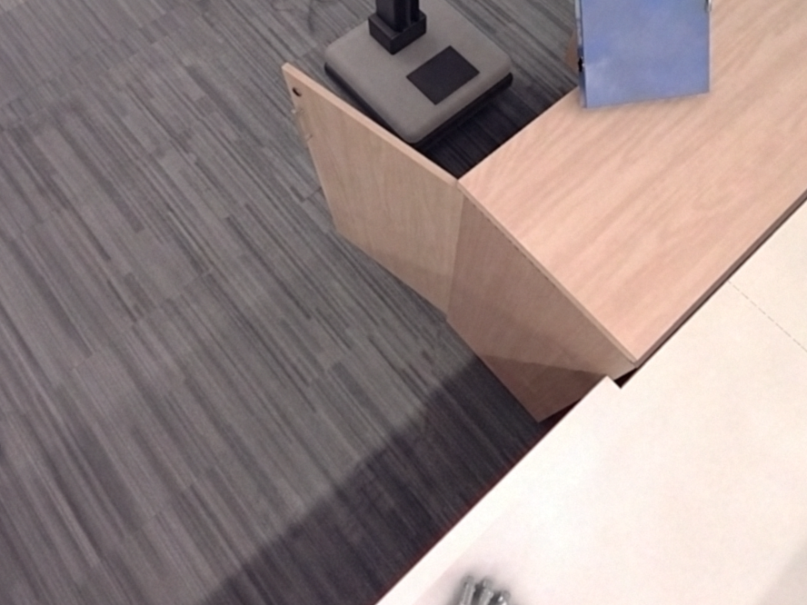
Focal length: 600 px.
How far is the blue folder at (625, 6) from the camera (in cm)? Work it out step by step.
Real size ≈ 24.4 cm
Edge pixels: (574, 9), (711, 2)
Apparent size = √((711 − 574)² + (9 − 2)²) = 137 px
Distance from the camera = focal length × real size ÷ apparent size = 600 × 24.4 ÷ 137 = 106.9 cm
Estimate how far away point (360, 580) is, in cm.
157.1
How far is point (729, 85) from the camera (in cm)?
113.5
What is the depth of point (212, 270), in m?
1.907
